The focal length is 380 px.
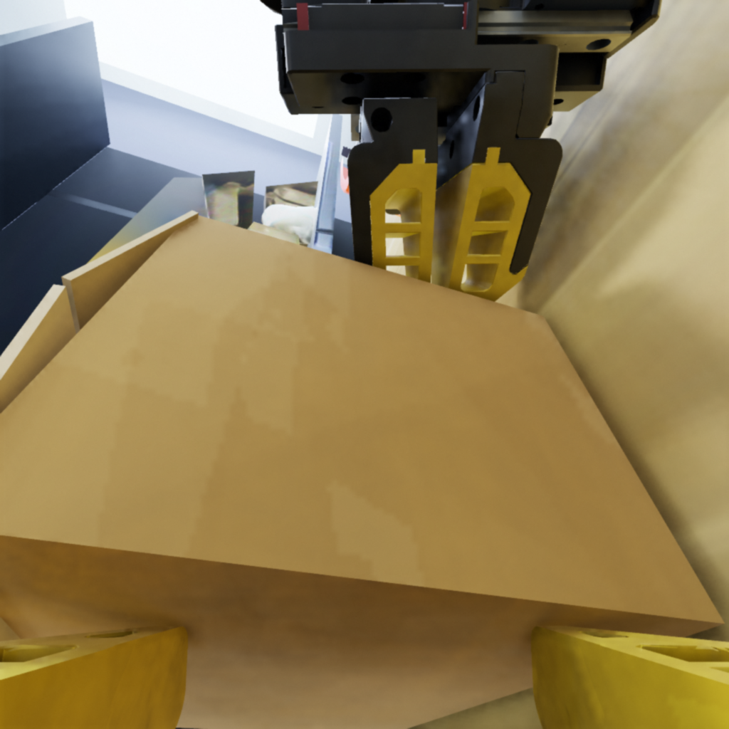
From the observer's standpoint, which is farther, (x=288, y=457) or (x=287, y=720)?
(x=287, y=720)

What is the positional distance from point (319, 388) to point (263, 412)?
0.013m

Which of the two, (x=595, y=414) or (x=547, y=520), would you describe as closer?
(x=547, y=520)

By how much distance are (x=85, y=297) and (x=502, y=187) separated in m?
0.111

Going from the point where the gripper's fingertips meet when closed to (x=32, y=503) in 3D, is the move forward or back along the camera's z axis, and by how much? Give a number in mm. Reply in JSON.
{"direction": "back", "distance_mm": 20}

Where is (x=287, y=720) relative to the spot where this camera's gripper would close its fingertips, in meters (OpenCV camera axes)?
(-0.028, 0.080, 0.074)

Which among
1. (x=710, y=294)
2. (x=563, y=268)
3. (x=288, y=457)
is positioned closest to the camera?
(x=288, y=457)

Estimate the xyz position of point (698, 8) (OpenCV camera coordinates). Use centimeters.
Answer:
(9.3, -9.9, 10.5)

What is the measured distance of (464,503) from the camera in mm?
67

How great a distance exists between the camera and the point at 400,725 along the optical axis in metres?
0.151

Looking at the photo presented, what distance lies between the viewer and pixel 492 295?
13.2 cm

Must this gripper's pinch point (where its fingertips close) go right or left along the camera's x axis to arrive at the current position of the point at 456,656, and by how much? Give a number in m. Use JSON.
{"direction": "right", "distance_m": 0.020}

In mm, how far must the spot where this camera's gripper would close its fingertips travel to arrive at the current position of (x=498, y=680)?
52

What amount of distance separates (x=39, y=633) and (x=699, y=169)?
0.177 m

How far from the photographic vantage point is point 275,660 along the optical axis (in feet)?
0.271

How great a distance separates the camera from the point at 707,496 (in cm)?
7.9

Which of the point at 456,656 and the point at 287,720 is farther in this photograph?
the point at 287,720

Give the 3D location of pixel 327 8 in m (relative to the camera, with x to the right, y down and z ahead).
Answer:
(-0.009, -0.087, 0.092)

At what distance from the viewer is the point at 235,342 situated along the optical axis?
7.9cm

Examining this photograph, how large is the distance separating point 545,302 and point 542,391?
0.053 meters

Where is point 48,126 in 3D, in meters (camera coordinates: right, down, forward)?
(-1.004, -0.758, 1.199)

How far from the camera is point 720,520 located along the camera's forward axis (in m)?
0.076

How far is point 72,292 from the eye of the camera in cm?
7.7

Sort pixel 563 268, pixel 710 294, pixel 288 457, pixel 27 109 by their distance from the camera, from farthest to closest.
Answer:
pixel 27 109
pixel 563 268
pixel 710 294
pixel 288 457

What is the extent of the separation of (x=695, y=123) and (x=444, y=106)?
0.234 ft

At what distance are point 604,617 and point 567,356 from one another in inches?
2.96

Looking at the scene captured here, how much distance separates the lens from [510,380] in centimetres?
10.0
